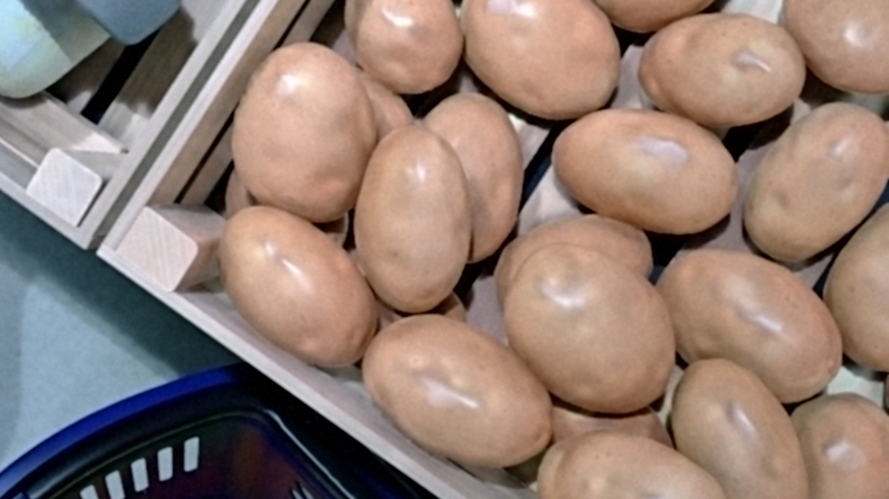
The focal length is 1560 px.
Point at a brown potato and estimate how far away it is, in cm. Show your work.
Location: (598, 316)
Opposite edges: (508, 288), (672, 370)
Span in the image = sqrt((672 - 508)^2 + (370 - 288)^2) = 183 px
True span: about 8.2 cm
Depth = focal length * true span / span in the image = 1560 * 8.2 / 183 = 69.9 cm
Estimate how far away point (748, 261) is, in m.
0.735
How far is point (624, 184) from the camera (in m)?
0.745
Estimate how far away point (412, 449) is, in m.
0.703
